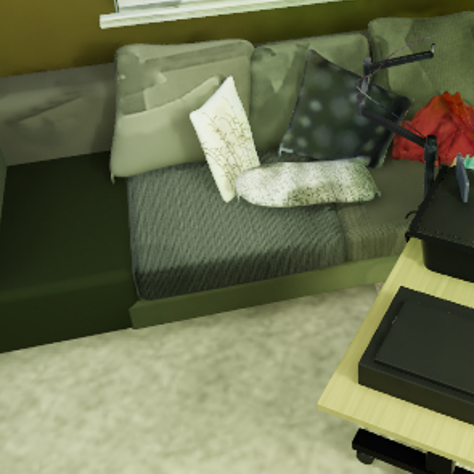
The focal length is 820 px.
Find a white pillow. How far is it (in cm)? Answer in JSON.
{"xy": [224, 142], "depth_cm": 336.2}
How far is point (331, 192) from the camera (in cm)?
335.8
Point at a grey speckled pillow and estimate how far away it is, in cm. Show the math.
Location: (346, 180)
Edge pixels: (234, 186), (374, 180)
Size in pixels = sqrt((374 - 234)**2 + (186 - 180)**2) = 140 px
True size ~ 57.9 cm
Distance from the camera = focal length * true size / size in pixels = 820 * 57.9 / 140 = 339.1 cm
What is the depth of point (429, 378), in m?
2.16
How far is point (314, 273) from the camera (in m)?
3.37
